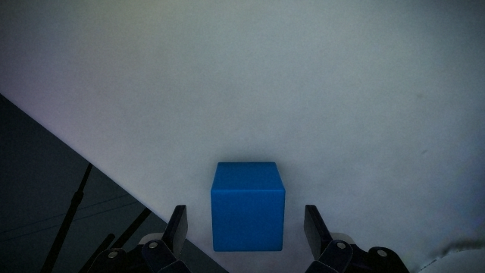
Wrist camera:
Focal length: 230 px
Q1. how far is point x=305, y=179 in front of gripper along the direction its pointing
A1. 2.7 centimetres

Q2. Give the lateral move that would center the gripper on point x=162, y=158.
A2. 7.1 centimetres to the left

Q3. Does the extended centerline of the gripper come within 4 centimetres of point x=184, y=165? Reply YES or NO.
A3. NO

Q4. how far should the hand go to the side and up or down to be in front of point x=305, y=179
A4. 5.3 centimetres to the right / 1.0 centimetres up

